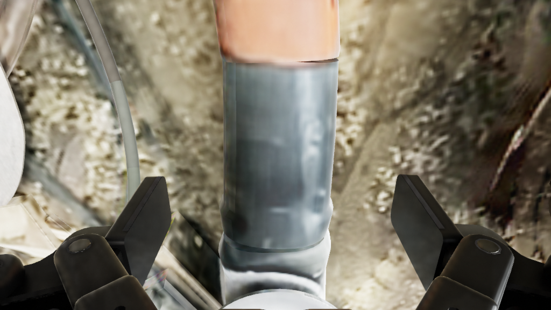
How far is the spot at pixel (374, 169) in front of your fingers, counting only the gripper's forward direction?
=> 0.068 meters ahead.
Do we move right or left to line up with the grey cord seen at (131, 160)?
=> Looks like left.
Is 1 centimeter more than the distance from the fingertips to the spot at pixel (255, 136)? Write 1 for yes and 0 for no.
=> 0
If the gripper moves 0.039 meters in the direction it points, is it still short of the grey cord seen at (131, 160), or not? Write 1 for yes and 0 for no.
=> 0
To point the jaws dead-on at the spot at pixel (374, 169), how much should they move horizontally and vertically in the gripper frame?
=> Shift 0.061 meters right and 0.032 meters down.
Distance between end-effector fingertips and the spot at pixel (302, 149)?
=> My estimate: 0.018 meters.
